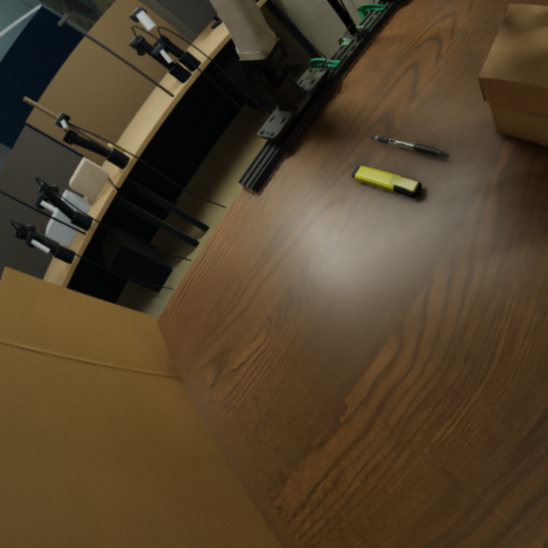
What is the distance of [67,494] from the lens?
0.239 meters

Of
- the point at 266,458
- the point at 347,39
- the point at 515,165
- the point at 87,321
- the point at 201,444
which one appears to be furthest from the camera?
the point at 347,39

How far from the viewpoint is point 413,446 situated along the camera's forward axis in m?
0.301

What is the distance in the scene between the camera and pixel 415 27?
54.3cm

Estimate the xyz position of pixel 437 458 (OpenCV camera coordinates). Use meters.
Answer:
(0.169, 0.187, 0.279)

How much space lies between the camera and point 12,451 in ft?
0.767

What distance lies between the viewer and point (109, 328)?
56.6 centimetres

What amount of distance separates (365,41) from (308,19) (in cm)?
154.9

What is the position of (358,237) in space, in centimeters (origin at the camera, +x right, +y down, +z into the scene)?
(11.7, -5.0, 45.4)

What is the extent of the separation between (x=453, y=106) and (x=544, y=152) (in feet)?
0.549

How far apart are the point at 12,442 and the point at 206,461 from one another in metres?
0.265

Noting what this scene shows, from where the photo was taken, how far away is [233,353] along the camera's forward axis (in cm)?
52.4

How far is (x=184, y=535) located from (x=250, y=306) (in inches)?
13.91

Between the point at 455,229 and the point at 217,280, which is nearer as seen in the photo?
the point at 455,229

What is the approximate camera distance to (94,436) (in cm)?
33.4

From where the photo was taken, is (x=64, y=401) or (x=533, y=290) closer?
(x=533, y=290)

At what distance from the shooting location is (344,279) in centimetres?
44.3
